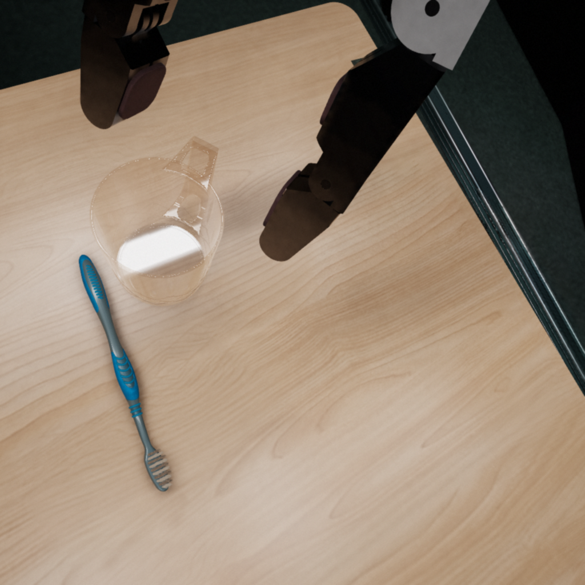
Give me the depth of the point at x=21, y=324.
about 32.7 centimeters

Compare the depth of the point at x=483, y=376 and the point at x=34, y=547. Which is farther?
the point at x=483, y=376

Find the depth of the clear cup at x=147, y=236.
about 36.1 centimeters

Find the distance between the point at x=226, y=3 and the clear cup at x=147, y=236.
about 110.2 centimeters

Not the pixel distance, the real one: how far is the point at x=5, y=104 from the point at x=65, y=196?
about 9.0 centimeters

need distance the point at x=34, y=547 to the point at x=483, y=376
about 37.6 centimeters

